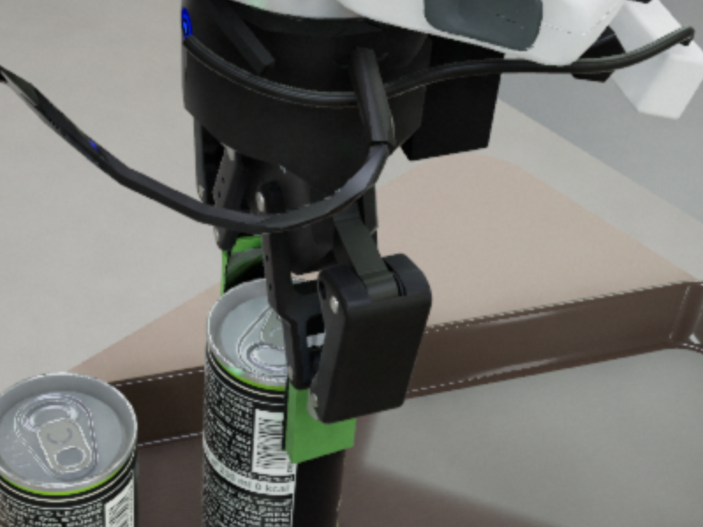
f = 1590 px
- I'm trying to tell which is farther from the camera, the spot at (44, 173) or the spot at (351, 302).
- the spot at (44, 173)
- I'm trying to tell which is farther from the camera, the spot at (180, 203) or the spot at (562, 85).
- the spot at (562, 85)
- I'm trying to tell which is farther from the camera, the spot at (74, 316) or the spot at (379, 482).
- the spot at (74, 316)
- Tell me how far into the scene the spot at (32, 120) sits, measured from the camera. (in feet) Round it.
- 8 ft
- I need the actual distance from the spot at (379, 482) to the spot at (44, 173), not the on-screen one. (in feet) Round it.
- 5 ft
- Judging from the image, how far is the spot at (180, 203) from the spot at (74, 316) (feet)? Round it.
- 5 ft
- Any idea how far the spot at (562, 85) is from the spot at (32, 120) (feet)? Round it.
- 3 ft
